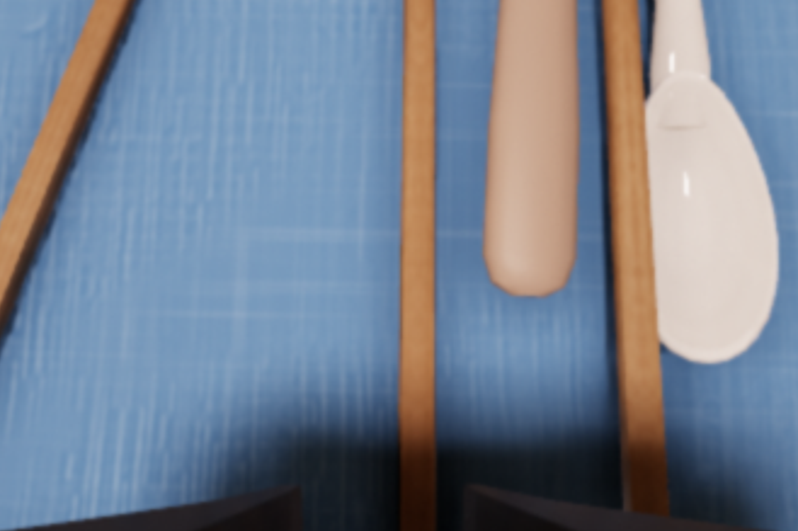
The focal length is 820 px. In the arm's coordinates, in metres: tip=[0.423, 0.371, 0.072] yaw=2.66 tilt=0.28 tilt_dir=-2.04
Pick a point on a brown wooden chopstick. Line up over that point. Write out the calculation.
Brown wooden chopstick: pixel (413, 127)
Where the gripper would land: (382, 506)
Error right in the picture ~ 0.006 m
Error up in the picture ~ 0.067 m
Picture right, in the arm's axes = (cos(yaw), sin(yaw)) = (cos(2.66), sin(2.66)) = (-0.886, 0.463)
Picture up, in the arm's axes = (-sin(yaw), cos(yaw)) = (-0.463, -0.886)
Move = error right * picture right + error up * picture up = 0.006 * (-0.886, 0.463) + 0.067 * (-0.463, -0.886) = (-0.036, -0.057) m
Goal = tip + move = (0.423, 0.371) + (-0.036, -0.057) = (0.387, 0.314) m
Length of the move = sqrt((-0.036)**2 + (-0.057)**2) = 0.067 m
Lined up before moving (within 0.02 m)? 0.067 >= 0.02, so no
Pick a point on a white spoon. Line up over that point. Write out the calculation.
White spoon: pixel (704, 197)
Where the gripper would land: (382, 506)
Error right in the picture ~ 0.059 m
Error up in the picture ~ 0.054 m
Picture right, in the arm's axes = (cos(yaw), sin(yaw)) = (cos(2.66), sin(2.66)) = (-0.886, 0.463)
Picture up, in the arm's axes = (-sin(yaw), cos(yaw)) = (-0.463, -0.886)
Move = error right * picture right + error up * picture up = 0.059 * (-0.886, 0.463) + 0.054 * (-0.463, -0.886) = (-0.077, -0.021) m
Goal = tip + move = (0.423, 0.371) + (-0.077, -0.021) = (0.346, 0.350) m
Length of the move = sqrt((-0.077)**2 + (-0.021)**2) = 0.080 m
Lined up before moving (within 0.02 m)? 0.080 >= 0.02, so no
